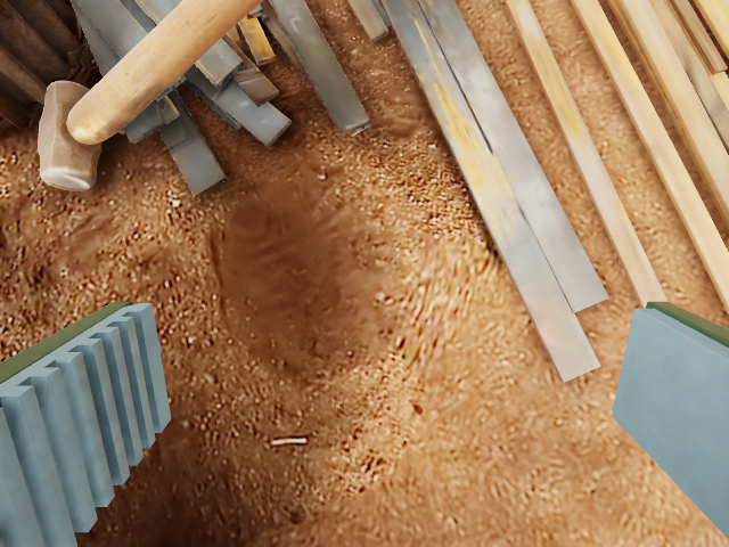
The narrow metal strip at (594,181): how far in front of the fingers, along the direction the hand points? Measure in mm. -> ~276 millimeters
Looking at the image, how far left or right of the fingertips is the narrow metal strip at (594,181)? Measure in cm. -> 19.0 centimeters to the right
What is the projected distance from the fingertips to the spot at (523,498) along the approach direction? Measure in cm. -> ~17.0 centimeters
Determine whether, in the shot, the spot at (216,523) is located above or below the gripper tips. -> below
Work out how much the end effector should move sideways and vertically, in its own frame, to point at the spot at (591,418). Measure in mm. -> 172 millimeters to the right / 159 millimeters down
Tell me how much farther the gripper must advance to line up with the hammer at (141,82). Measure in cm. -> ~23.5 centimeters
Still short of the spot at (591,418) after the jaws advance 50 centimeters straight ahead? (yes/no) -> no
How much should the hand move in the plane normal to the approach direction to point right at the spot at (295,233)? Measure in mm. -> 66 millimeters to the left / 29 millimeters down
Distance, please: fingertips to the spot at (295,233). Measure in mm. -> ~289 millimeters
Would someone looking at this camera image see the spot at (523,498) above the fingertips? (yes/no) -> no
